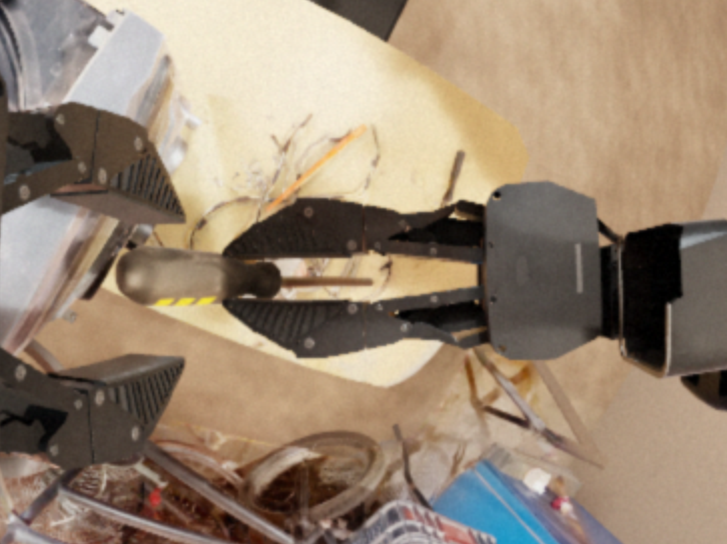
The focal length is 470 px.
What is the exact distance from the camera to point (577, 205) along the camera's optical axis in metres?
0.197

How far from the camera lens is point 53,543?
0.604 meters

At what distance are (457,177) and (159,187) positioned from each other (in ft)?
1.883

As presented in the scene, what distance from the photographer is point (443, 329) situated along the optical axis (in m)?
0.230

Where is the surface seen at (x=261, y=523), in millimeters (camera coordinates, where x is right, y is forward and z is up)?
(-241, 1037, -633)

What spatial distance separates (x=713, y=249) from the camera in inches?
4.44

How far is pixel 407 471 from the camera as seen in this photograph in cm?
160.3

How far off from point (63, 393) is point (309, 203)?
0.155 meters

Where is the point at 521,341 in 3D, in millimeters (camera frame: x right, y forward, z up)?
(70, 200, -31)

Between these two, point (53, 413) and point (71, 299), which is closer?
point (53, 413)

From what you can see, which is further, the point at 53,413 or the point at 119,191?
the point at 119,191

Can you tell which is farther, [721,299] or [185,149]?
[185,149]

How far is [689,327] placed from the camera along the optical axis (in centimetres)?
11.5

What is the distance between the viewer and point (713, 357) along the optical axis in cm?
11.3

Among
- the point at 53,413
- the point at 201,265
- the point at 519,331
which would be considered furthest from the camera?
the point at 201,265

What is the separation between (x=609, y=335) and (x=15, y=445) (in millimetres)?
217

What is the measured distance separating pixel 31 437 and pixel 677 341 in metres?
0.177

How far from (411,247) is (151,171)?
0.123 m

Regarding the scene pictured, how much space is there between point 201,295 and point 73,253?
9.4 cm

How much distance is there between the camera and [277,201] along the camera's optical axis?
589mm

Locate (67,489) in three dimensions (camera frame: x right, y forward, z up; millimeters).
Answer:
(-584, 745, -459)

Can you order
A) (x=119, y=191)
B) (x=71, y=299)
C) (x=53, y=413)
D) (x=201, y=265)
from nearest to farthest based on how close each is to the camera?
(x=53, y=413), (x=119, y=191), (x=201, y=265), (x=71, y=299)

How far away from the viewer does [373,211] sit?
0.227 metres
